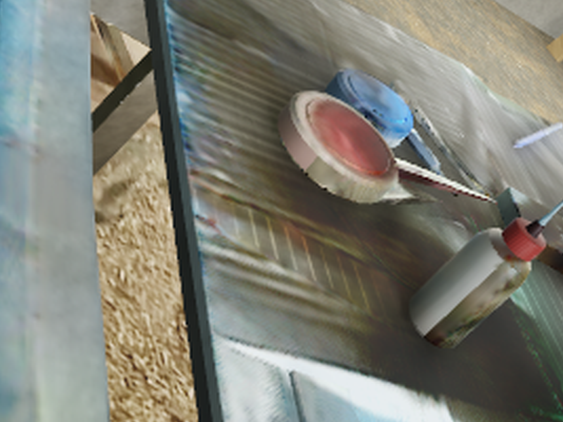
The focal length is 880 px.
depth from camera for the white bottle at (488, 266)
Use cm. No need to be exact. 50 cm.
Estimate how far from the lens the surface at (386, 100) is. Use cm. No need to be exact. 69 cm.
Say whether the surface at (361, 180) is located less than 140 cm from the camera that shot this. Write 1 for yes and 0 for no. 1
